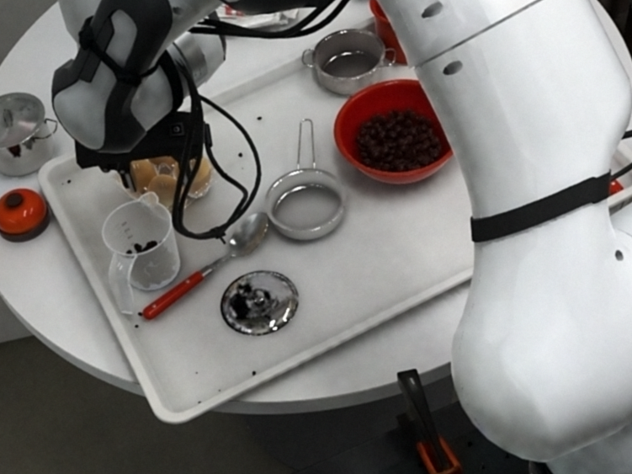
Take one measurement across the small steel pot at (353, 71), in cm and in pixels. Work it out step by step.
True size ≈ 10.0 cm
Edges: (321, 84), (376, 35)
Size in the image = √((376 - 321)² + (84 - 35)²) = 74 px
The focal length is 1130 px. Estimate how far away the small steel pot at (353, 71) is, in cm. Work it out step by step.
Depth = focal length · true size / size in the image = 1130 · 10.0 / 74 = 152.7 cm
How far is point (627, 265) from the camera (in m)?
0.640
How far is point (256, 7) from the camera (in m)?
0.704
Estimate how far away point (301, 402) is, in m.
1.247
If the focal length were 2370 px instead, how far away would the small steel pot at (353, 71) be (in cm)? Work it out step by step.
Depth = focal length · true size / size in the image = 2370 · 10.0 / 74 = 320.3 cm
